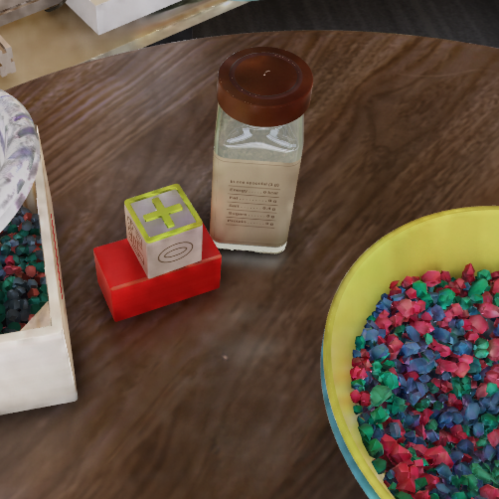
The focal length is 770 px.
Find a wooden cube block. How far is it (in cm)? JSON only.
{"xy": [158, 244], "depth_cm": 35.9}
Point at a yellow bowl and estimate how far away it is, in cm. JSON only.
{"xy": [468, 238], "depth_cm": 35.3}
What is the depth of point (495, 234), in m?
0.353
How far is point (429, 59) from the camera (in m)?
0.537
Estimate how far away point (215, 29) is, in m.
2.250
